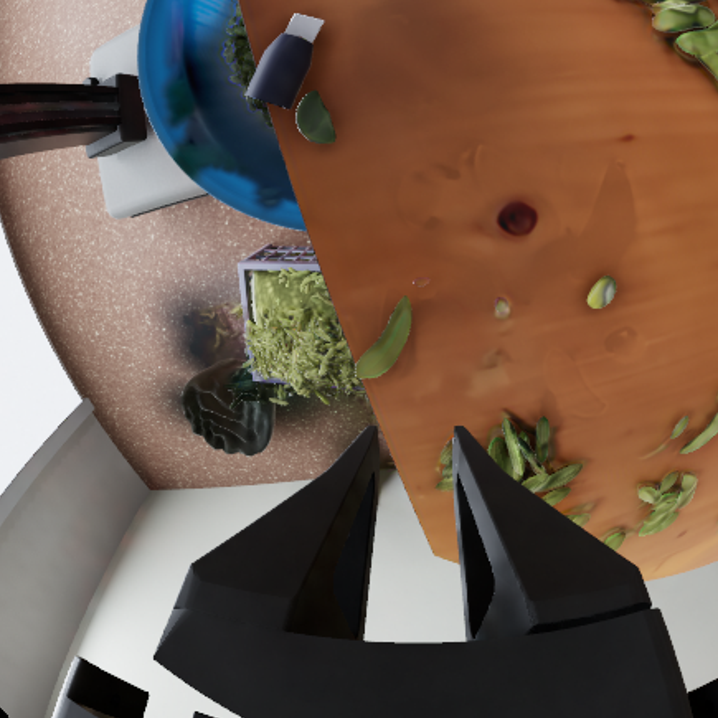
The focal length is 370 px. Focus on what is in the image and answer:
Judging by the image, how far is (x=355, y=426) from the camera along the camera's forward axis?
1.197 meters

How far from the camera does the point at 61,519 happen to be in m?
1.080

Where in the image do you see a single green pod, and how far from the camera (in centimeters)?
(375,367), 16.6 centimeters

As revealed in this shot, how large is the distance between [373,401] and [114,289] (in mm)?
1234

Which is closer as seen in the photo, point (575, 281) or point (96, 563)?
point (575, 281)

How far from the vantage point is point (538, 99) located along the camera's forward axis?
103 mm

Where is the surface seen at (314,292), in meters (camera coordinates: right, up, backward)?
(-0.092, 0.133, -0.747)

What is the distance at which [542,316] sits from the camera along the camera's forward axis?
14.6 centimetres

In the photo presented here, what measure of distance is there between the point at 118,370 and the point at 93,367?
15.1cm

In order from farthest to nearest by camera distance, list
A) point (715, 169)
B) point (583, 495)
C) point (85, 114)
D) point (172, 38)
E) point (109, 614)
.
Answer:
point (109, 614) > point (85, 114) > point (172, 38) > point (583, 495) > point (715, 169)

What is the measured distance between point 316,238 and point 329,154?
0.034 m

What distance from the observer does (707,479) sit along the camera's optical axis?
187 mm

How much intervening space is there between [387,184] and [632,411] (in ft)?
0.570

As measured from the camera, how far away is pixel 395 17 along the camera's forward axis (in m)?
0.095

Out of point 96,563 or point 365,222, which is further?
point 96,563

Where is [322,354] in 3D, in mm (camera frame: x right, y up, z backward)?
(-74, 10, -763)

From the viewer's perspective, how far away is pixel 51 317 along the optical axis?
1.162 meters

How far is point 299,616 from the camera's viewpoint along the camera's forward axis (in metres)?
0.042
